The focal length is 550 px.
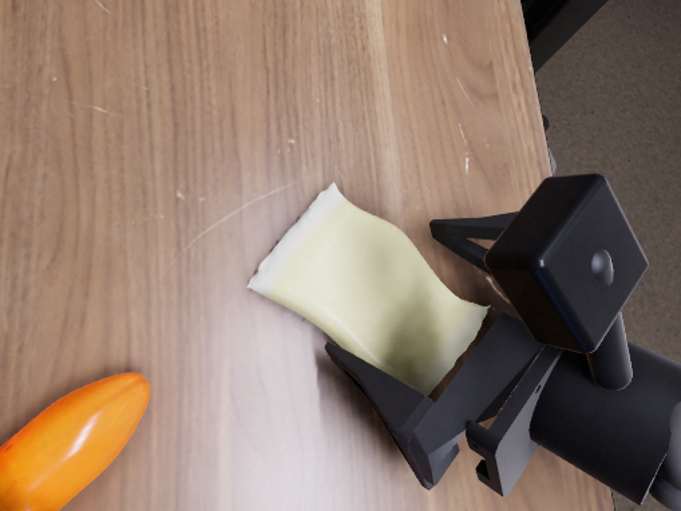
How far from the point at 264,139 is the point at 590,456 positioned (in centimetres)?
23.2

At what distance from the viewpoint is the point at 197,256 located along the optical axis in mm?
300

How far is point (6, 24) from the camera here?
308 millimetres

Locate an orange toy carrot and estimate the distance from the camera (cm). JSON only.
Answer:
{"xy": [78, 427], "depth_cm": 23.2}

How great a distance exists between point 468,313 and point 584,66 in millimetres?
1504

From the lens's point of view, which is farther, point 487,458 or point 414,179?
point 414,179

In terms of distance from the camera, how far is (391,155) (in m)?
0.346

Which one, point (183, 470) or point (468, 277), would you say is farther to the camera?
point (468, 277)

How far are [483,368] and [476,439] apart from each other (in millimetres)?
28

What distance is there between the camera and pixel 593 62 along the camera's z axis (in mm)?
1581

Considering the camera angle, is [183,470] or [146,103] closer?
[183,470]

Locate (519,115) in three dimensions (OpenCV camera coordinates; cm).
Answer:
(12.1, -9.5, 37.8)

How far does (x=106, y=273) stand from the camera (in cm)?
28.6

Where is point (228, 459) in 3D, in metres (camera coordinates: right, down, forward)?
(-0.057, 0.103, 0.278)

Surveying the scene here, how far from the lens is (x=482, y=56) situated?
0.383m

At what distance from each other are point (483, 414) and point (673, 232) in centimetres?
152.7

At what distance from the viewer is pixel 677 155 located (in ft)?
5.134

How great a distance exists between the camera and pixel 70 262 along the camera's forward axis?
28.3 cm
